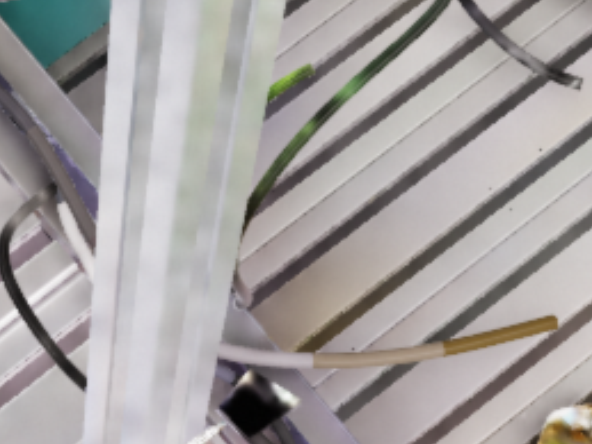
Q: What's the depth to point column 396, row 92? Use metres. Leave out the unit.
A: 1.60
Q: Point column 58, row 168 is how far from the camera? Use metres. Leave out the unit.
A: 1.51
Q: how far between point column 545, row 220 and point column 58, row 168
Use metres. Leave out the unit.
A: 0.21
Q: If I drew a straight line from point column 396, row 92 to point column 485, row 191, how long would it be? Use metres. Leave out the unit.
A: 0.06
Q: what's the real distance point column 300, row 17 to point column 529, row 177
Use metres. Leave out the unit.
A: 0.12
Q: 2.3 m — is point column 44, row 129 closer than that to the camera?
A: yes
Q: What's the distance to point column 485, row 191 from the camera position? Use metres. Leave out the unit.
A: 1.58
